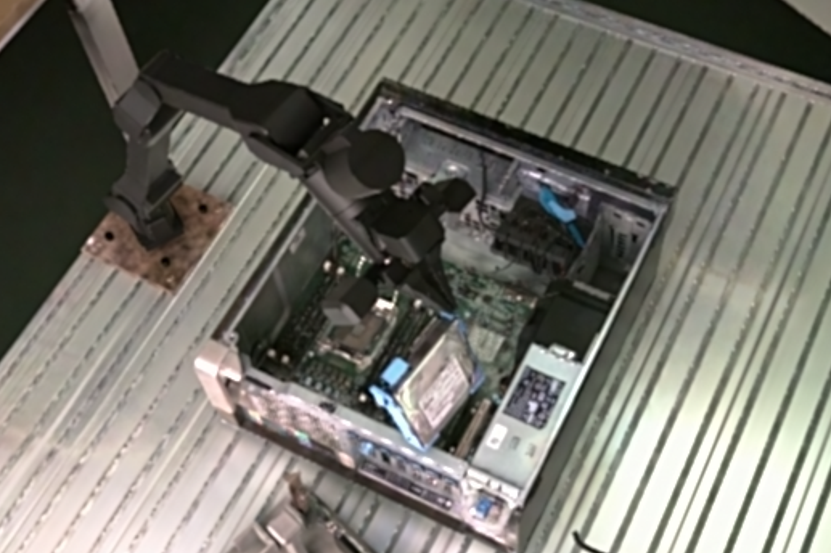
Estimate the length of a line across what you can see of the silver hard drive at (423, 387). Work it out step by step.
Physical span ≈ 11.6 cm
Edge pixels: (396, 422), (466, 335)
Apparent span = √((466 − 396)² + (422 − 335)²) = 112 px
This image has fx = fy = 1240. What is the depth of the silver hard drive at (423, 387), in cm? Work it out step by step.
Depth = focal length × physical span / apparent span = 1240 × 11.6 / 112 = 128.4 cm
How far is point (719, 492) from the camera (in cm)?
149.6
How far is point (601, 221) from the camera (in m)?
1.546
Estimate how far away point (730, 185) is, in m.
1.724
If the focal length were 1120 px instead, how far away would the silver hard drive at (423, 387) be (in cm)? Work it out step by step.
Depth = focal length × physical span / apparent span = 1120 × 11.6 / 112 = 116.0 cm
